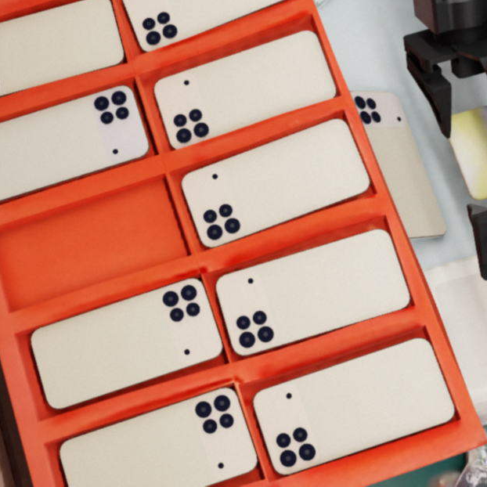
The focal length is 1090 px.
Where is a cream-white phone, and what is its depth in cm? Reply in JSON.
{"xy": [213, 203], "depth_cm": 102.2}
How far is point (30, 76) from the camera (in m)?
1.071
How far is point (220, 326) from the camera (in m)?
1.003
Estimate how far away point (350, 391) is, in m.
0.965
